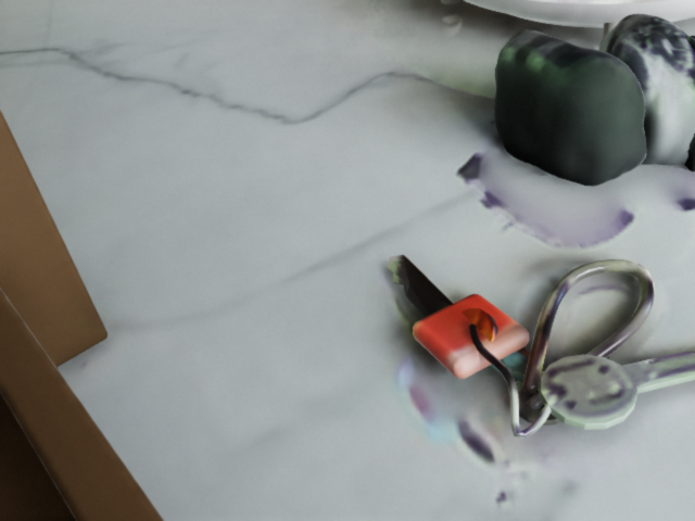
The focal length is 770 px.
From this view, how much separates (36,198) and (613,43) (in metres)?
0.191

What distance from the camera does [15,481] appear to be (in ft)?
0.523

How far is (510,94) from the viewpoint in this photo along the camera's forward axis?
0.261 m

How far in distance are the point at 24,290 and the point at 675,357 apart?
0.542 feet

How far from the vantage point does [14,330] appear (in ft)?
0.481

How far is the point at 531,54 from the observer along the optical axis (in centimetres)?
25.2

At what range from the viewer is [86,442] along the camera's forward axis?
0.123m

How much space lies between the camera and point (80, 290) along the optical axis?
0.694 feet

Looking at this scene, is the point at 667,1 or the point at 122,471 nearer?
the point at 122,471

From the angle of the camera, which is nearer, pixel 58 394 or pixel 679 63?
pixel 58 394

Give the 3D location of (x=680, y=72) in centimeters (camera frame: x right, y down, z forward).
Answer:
(10.5, -5.9, 24.2)

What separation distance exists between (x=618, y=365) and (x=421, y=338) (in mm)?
48

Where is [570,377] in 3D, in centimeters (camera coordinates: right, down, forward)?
(5.3, 2.8, 18.3)

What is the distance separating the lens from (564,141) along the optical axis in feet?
0.799

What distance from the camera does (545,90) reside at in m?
0.246

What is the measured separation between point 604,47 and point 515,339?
13.2cm

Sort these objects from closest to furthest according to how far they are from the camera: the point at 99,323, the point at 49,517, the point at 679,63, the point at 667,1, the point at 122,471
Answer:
the point at 122,471, the point at 49,517, the point at 99,323, the point at 679,63, the point at 667,1
